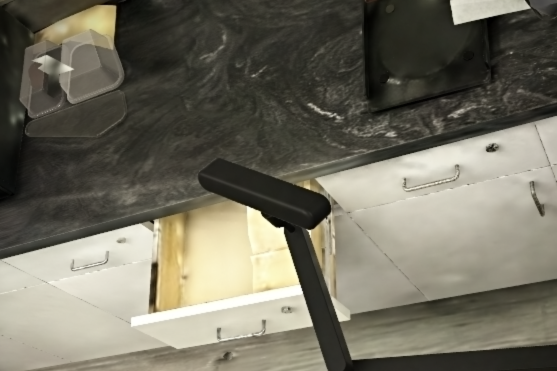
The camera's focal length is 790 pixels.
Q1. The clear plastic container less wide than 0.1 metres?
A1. No

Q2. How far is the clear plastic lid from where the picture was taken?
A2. About 1.76 metres

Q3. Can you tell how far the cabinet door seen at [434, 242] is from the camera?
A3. About 1.72 metres

